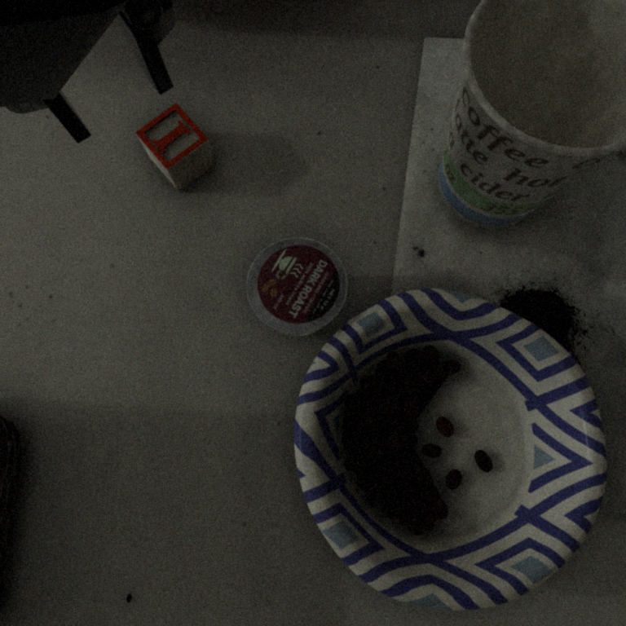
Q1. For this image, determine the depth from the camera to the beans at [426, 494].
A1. 0.288 m, roughly.

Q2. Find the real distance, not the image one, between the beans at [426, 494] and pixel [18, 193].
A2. Roughly 0.291 m.

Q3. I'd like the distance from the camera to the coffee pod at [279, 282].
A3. 0.282 m.

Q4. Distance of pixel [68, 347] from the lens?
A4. 0.322 m or so.

